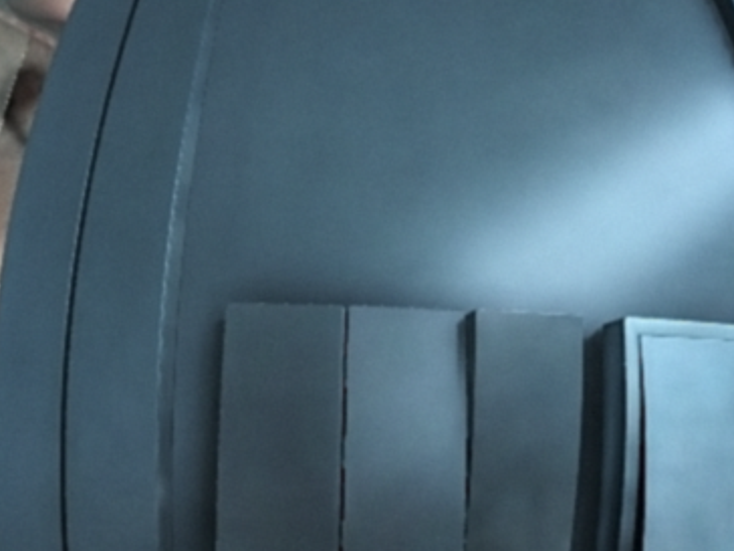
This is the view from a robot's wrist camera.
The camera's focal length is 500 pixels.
Check: the point at (591,380) nearer than 300 mm to camera? (yes/no)
Yes.
Which object has the greater depth, the point at (680,287) or the point at (579,344)?
The point at (680,287).
Depth estimate for the point at (372,67), please.
Approximately 143 mm.
How much distance separates the camera from the point at (571,91)?
Approximately 148 mm.
From where this photo was taken, how far away is the point at (91,7)?
Approximately 136 mm.
Compute the depth of the point at (440,138) in camera coordinates.
Approximately 138 mm.
